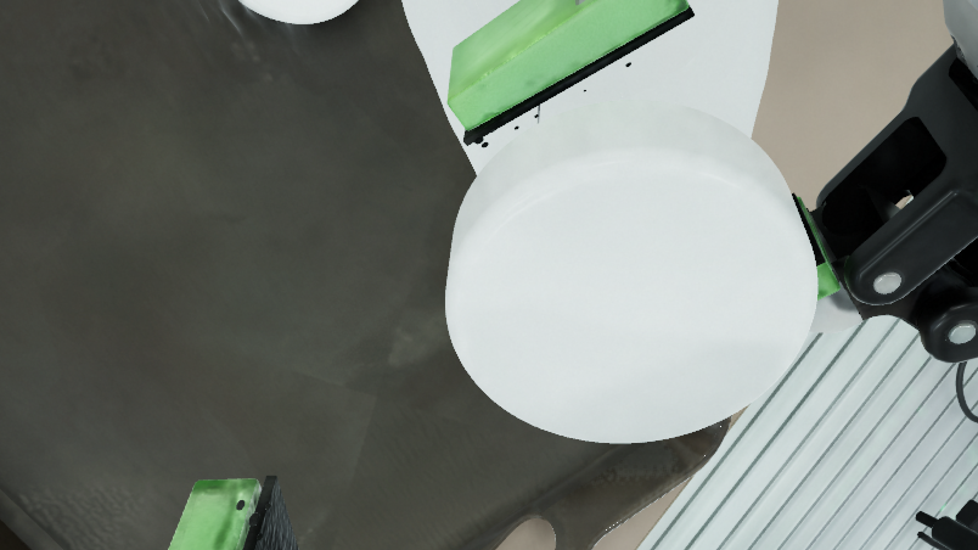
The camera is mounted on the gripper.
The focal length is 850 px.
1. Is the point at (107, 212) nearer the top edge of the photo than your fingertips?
Yes.
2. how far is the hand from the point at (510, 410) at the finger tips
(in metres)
About 0.035 metres.
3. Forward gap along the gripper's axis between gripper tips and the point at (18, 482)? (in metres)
About 0.130 metres.
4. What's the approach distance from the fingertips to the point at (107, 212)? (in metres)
About 0.174 metres.
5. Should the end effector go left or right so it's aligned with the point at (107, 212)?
Left.
